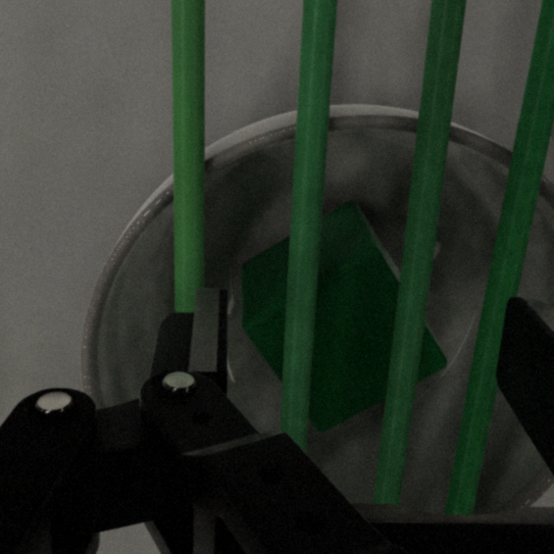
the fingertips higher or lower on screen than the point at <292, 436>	higher
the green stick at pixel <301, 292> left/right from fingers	10 mm left
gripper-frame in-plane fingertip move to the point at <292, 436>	11 mm left / 50 mm down
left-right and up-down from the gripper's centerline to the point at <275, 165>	13 mm left / 12 mm up
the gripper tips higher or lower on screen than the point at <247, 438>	higher
